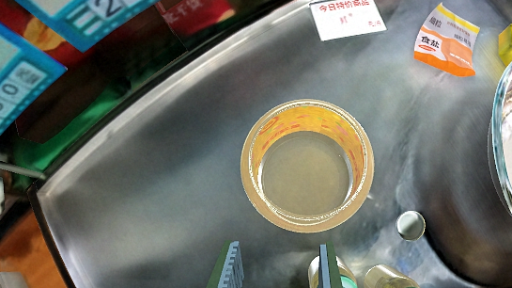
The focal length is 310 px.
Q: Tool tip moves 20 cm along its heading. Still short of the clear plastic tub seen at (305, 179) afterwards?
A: yes
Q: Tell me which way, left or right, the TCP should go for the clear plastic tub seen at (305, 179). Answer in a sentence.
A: The clear plastic tub seen at (305, 179) lies to the gripper's right.
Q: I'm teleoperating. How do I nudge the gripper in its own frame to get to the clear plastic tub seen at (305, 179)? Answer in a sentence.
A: The TCP reaches the clear plastic tub seen at (305, 179) after a tool-frame translation of 2.0 cm right, 12.1 cm down and 34.5 cm forward.
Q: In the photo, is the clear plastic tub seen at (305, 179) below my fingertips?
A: No.
